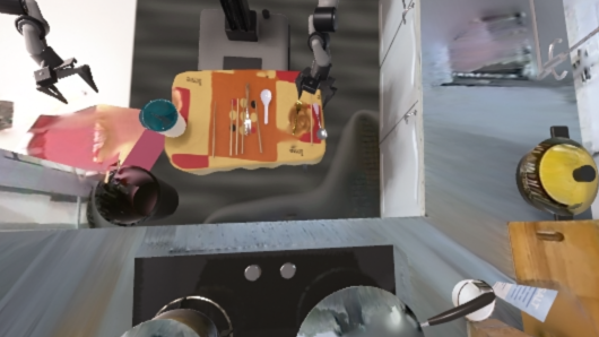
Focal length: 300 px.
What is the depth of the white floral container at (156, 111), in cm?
116.5
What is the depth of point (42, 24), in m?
0.776
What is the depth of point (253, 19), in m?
1.547
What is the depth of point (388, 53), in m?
1.585
